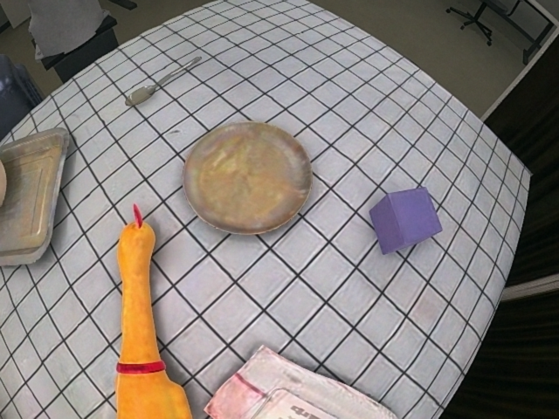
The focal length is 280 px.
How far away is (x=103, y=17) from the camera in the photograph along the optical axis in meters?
0.389

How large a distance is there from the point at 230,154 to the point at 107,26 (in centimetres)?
42.7

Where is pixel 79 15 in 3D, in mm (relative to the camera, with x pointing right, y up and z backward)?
(-369, 358, -322)

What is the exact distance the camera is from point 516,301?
1.757ft

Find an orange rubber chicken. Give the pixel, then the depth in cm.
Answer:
[139, 367], 17.1 cm

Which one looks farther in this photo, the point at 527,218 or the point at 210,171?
the point at 527,218

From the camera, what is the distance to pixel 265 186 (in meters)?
0.286

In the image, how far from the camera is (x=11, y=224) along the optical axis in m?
0.235

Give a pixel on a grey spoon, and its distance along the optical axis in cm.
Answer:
(143, 91), 32.3 cm

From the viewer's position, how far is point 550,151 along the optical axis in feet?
1.319

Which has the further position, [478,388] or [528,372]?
[478,388]

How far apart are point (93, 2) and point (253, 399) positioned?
67.7 cm

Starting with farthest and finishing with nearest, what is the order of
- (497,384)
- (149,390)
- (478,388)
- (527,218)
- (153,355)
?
(527,218)
(478,388)
(497,384)
(153,355)
(149,390)

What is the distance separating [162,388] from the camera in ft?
0.562

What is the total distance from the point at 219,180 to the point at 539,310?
0.735 m

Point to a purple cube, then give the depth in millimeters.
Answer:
(403,228), 233 millimeters

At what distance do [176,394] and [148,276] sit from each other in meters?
0.106

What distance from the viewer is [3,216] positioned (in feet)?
0.775

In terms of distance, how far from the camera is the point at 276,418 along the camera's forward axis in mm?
185

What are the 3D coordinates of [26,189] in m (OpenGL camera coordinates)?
(-0.332, 0.026, -0.254)
